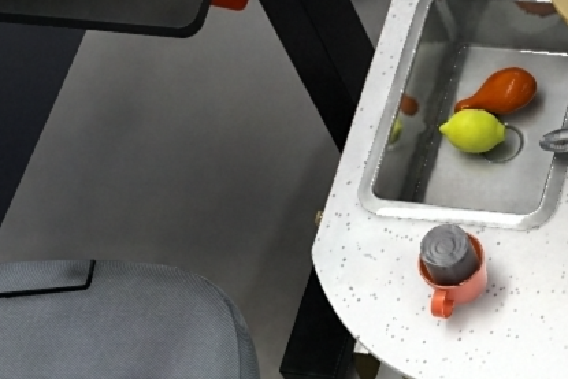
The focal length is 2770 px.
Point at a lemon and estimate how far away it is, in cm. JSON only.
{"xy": [490, 132], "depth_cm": 253.6}
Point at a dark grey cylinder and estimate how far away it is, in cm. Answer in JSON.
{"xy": [440, 248], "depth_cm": 236.3}
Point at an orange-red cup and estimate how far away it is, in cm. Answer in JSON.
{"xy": [468, 290], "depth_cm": 238.2}
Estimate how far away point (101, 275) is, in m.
2.666
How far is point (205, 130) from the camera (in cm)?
328.8
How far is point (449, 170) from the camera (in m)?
2.563
